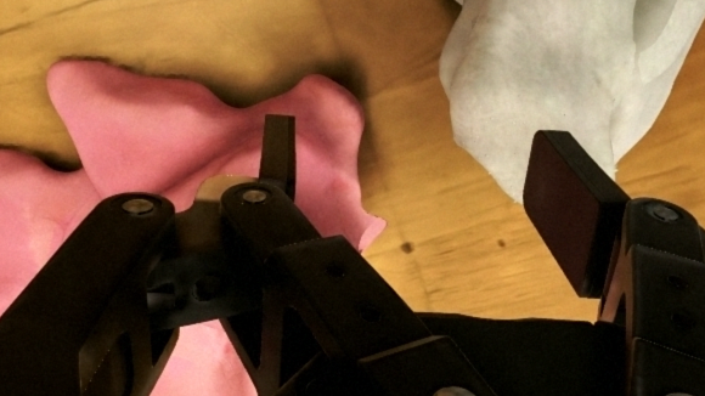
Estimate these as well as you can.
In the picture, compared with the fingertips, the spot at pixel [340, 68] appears higher.
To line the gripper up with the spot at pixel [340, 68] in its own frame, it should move 0.9 centimeters left and 2.0 centimeters down.
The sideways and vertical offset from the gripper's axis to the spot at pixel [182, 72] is 7.4 centimeters left and 2.2 centimeters down.
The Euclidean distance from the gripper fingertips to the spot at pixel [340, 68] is 12.2 centimeters.
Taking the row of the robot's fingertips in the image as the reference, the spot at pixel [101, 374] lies below it.
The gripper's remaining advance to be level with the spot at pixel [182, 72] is 12.1 centimeters.
